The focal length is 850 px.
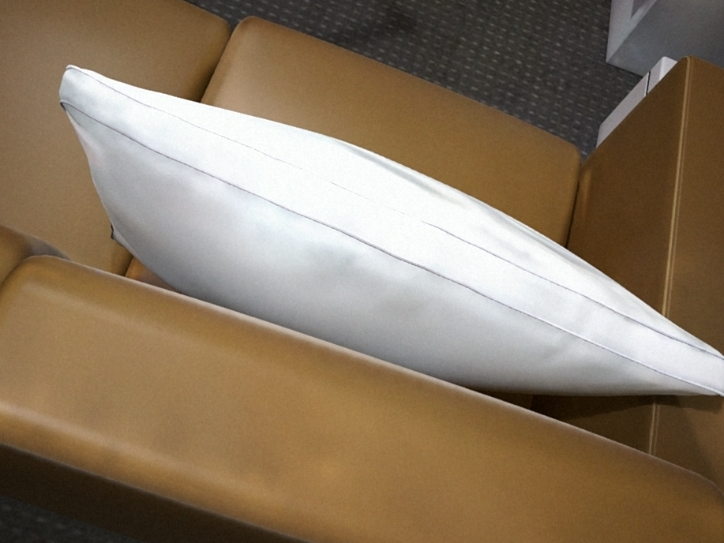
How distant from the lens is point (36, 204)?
1071 mm

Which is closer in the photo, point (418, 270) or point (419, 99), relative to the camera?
point (418, 270)

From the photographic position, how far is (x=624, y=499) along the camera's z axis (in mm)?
645

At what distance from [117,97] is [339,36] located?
122.2cm

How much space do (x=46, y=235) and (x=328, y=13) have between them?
103.8 cm

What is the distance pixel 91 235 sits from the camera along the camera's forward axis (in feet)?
3.55

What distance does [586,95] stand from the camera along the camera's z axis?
1992 mm

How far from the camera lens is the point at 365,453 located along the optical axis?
609 millimetres

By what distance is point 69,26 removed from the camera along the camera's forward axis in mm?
1161

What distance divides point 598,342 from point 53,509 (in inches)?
31.55

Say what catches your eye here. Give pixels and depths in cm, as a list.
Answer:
- white pillow (489, 278): 76.7 cm

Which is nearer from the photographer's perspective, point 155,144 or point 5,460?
point 155,144

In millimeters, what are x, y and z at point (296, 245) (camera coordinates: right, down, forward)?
(-59, -23, 762)

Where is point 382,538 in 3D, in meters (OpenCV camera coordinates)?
(0.014, 0.186, 0.590)

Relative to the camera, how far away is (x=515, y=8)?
6.733ft

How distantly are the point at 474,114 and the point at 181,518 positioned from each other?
70.9 cm

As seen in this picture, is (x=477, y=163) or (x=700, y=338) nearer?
(x=700, y=338)

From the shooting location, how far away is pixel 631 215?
3.608ft
